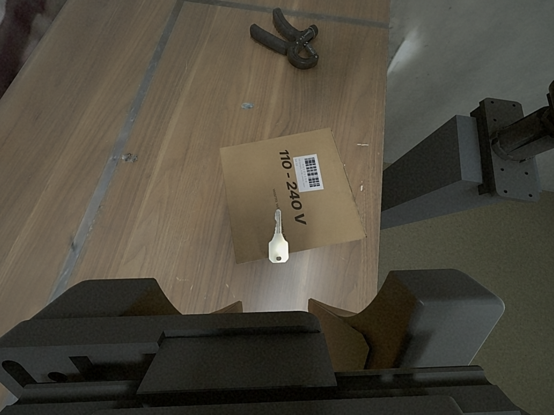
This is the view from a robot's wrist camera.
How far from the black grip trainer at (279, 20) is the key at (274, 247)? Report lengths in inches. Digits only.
18.6

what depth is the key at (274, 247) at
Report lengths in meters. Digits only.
0.208

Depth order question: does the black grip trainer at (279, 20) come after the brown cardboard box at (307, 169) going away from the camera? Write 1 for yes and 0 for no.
1

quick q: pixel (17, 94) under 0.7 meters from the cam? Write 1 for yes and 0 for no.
1

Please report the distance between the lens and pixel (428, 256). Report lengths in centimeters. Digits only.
114.3

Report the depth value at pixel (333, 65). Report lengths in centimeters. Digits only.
38.8

